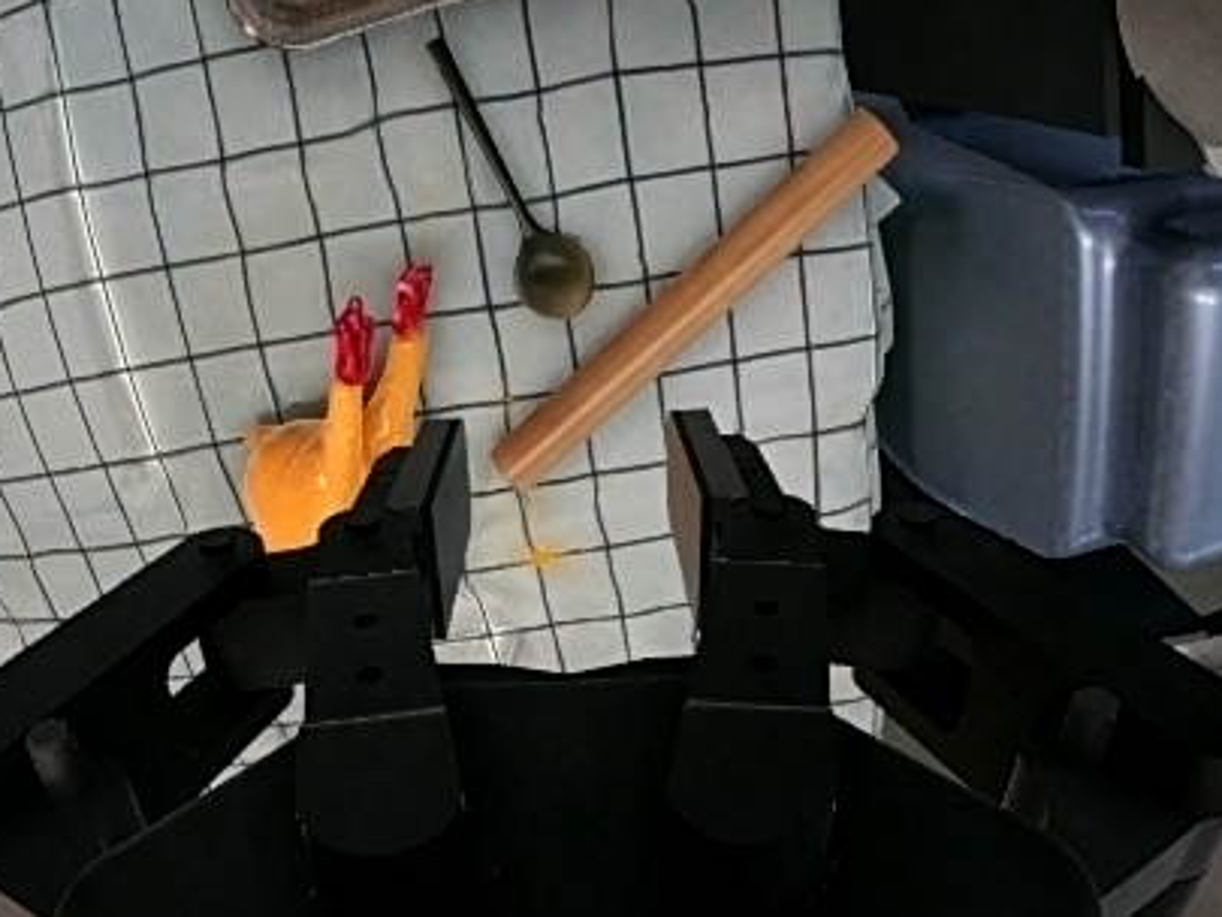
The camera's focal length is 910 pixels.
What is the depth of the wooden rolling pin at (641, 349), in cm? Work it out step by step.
Physical size ~ 23.6 cm
Opposite edges: (504, 478), (883, 124)
Apparent size = sqrt((883 - 504)**2 + (478 - 124)**2) = 519 px
Distance = focal length * physical size / apparent size = 910 * 23.6 / 519 = 41.4 cm
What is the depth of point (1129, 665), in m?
0.074
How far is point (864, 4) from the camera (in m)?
0.708
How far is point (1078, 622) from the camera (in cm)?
8.2
